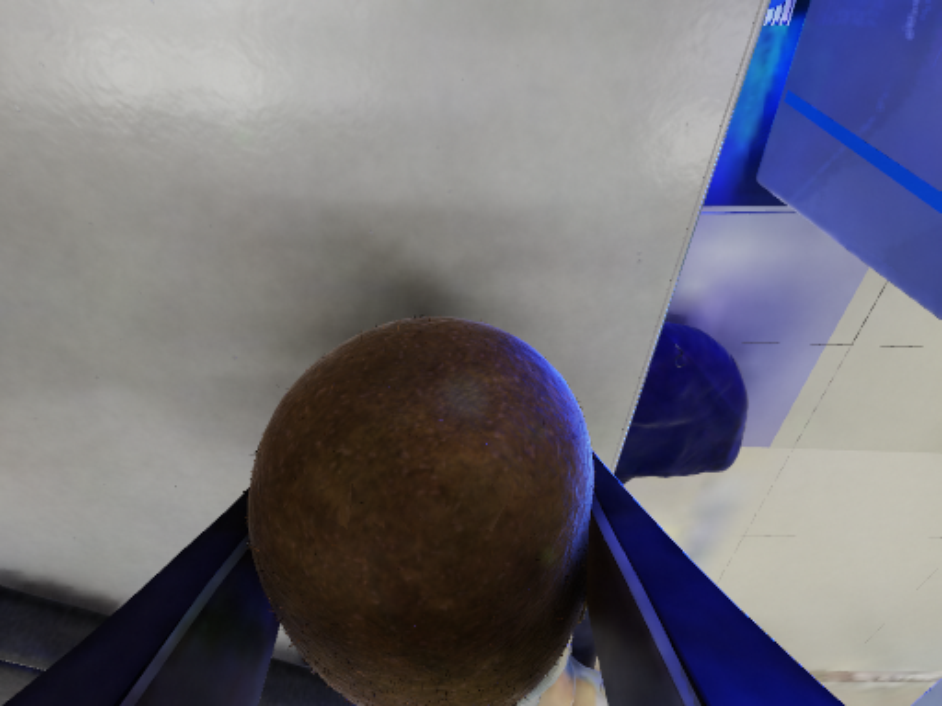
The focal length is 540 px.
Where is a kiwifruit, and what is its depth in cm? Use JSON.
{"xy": [389, 440], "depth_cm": 6.9}
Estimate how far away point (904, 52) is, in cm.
45.6
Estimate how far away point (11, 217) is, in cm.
10.4
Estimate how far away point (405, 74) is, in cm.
9.1
